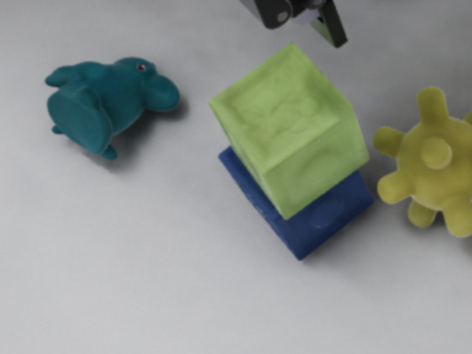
Any idea how wide the light green block at (310,149) is, in centimeters? A rough figure will do. 6cm
From the camera, how far is the teal toy at (84,87), in centimeters? A rough figure will do. 64cm
How far is it from the teal toy at (84,87) over to the yellow microbe shaped toy at (452,175), in centimeters? A rough figure will do. 22cm
